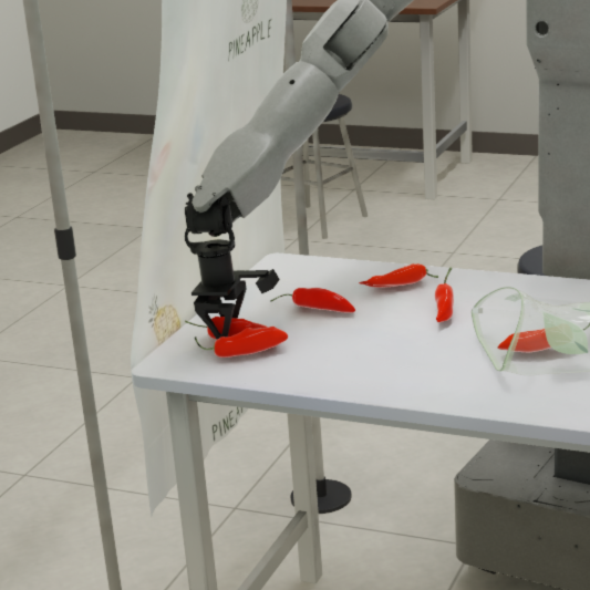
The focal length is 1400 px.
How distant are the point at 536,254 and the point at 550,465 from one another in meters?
0.753

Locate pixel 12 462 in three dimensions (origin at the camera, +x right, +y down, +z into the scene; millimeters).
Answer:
(-741, 440, 3702)

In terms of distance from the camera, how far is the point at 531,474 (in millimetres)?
2948

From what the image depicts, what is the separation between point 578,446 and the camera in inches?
84.83

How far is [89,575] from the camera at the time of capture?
10.405 feet

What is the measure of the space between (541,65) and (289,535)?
1.088 meters

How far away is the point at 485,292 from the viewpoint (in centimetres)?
260.9

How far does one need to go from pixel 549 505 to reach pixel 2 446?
5.305ft

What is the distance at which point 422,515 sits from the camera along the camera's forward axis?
3.308m

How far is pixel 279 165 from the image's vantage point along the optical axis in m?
2.419

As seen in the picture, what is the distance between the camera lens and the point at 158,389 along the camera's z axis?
236.8 centimetres

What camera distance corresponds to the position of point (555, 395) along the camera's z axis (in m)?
2.196

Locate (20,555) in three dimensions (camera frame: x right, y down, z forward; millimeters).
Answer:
(-639, 606, 3271)

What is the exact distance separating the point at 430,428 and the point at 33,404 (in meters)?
2.014

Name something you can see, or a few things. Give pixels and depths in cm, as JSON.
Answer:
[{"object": "red pepper", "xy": [267, 339], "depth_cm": 240.2}]
